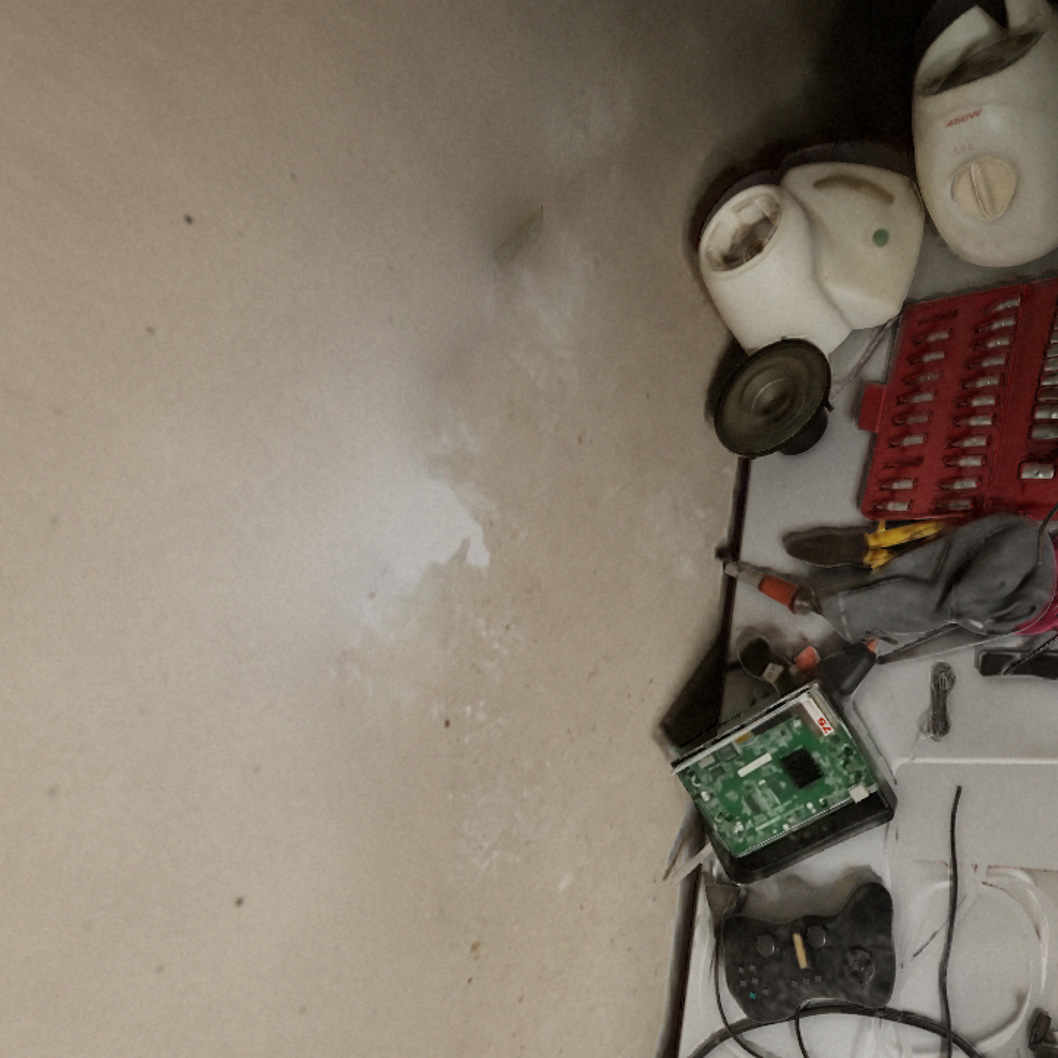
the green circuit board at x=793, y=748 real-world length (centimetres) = 15.5
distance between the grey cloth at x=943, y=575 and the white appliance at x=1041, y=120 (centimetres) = 38.1
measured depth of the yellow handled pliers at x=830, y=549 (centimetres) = 86.1
